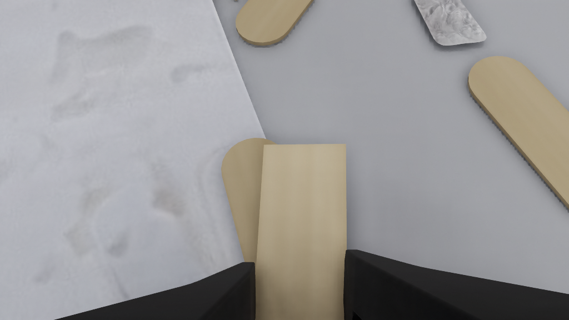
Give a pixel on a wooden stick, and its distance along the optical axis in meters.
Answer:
(507, 91), 0.177 meters

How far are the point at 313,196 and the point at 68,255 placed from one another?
7.5 centimetres

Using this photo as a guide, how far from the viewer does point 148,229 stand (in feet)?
0.543

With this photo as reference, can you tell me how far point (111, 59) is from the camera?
0.195 meters

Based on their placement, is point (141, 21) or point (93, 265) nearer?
point (93, 265)

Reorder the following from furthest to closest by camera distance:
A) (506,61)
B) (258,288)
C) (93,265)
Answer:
1. (506,61)
2. (93,265)
3. (258,288)

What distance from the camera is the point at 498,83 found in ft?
0.586

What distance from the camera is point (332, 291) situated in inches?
4.81

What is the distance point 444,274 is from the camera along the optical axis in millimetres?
76

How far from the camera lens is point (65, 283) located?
160 millimetres

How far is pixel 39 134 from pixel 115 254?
0.049 meters

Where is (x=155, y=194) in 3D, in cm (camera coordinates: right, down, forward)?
(-3.7, 1.0, 17.1)

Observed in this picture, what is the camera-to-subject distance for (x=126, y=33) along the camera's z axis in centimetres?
19.9

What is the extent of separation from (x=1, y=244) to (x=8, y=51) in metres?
0.069

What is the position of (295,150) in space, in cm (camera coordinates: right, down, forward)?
(0.3, -0.2, 13.8)

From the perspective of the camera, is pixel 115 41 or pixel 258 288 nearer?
pixel 258 288

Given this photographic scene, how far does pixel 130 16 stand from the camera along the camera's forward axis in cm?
20.2

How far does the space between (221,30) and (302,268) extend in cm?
10.0

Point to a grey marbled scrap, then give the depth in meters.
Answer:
(455, 24), 0.189 meters
